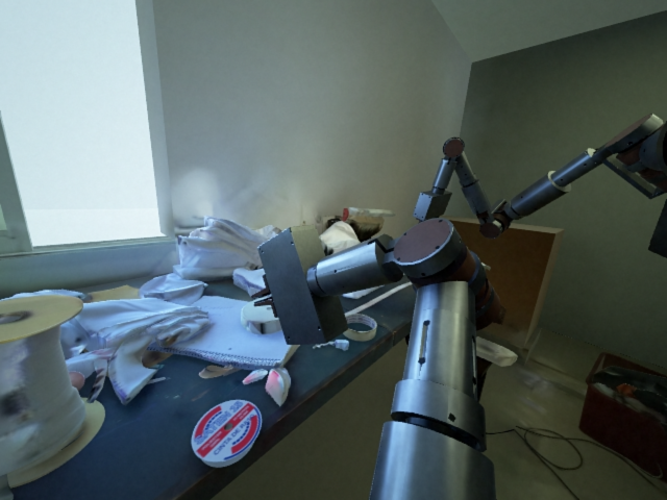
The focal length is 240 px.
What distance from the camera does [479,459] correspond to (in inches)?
4.58

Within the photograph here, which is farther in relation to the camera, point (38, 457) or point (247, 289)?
point (247, 289)

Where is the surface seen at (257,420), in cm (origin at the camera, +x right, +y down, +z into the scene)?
(-9.8, 22.0, 31.5)

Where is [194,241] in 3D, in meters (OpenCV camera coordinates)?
(-0.429, -0.027, 0.752)

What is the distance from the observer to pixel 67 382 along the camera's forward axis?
29.0cm

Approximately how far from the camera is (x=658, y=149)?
393 millimetres

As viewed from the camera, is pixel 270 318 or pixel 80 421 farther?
pixel 270 318

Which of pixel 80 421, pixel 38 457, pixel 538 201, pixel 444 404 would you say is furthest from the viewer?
pixel 538 201

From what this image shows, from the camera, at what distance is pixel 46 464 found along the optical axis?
26.7 centimetres

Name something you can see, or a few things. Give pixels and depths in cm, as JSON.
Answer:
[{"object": "white fabric scrap", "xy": [129, 379], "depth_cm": 36.3}, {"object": "white spiral notebook", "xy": [226, 332], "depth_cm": 50.4}]

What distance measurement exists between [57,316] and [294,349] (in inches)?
13.22

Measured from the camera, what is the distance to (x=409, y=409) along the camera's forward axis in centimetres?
13.7

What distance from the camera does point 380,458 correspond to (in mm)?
130

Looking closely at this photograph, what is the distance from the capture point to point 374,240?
230mm

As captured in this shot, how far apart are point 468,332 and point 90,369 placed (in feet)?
1.75

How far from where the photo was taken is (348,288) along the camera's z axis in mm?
252

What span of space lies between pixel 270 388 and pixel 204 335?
0.659ft

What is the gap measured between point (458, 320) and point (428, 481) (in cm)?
9.3
